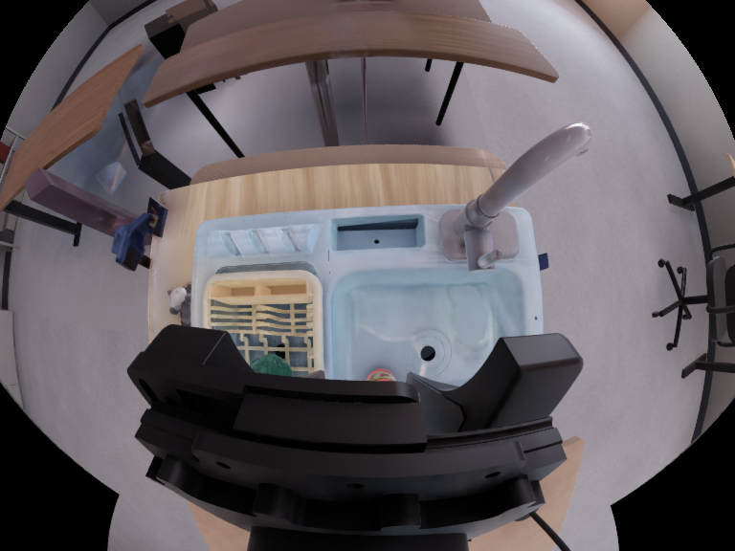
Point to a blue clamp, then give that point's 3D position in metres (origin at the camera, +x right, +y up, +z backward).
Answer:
(128, 257), at (-0.352, 0.026, -0.287)

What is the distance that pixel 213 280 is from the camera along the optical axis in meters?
0.252

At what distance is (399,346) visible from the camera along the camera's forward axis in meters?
0.306

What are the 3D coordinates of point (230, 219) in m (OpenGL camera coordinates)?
(-0.153, 0.062, -0.270)

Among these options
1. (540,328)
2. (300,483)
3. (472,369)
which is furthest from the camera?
(472,369)

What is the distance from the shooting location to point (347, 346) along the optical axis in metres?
0.300

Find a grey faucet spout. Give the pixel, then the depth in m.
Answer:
[563, 145], 0.111 m

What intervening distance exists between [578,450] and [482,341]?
37.4 cm

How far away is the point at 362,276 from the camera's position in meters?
0.279

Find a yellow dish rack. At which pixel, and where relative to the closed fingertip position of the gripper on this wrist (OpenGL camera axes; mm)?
(251,293), offset (-134, 42, -136)

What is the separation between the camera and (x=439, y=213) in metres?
0.269

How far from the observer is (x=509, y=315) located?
0.281 metres

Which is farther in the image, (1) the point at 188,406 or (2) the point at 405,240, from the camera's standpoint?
(2) the point at 405,240

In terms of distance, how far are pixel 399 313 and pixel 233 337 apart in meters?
0.203

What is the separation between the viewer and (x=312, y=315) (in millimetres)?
249

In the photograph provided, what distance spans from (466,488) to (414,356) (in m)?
0.285

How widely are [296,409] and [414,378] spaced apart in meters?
0.104

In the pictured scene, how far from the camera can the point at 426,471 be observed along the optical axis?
2.8cm

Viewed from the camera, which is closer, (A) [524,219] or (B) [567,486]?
(A) [524,219]

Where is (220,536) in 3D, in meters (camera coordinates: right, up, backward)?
(-0.304, -0.540, -0.308)
